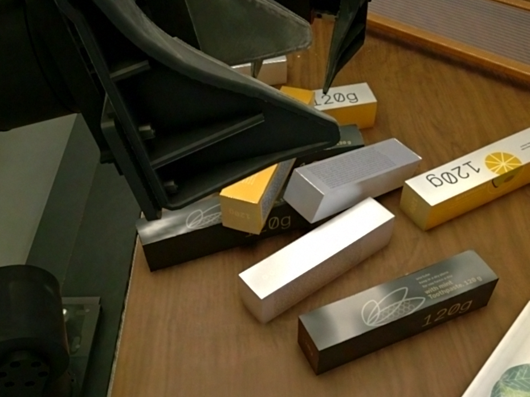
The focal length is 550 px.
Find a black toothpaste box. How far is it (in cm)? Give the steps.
Location: (333, 336)
Edge pixels: (300, 348), (491, 269)
Apparent size = √((491 − 300)² + (348 − 269)²) = 207 px
Actual size ≈ 18.6 cm
Depth = focal length × actual size ÷ apparent size = 550 × 18.6 ÷ 207 = 49.4 cm
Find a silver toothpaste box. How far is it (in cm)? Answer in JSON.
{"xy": [344, 174], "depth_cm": 54.8}
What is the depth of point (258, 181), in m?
0.525
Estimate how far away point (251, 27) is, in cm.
28.7
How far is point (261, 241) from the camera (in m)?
0.596
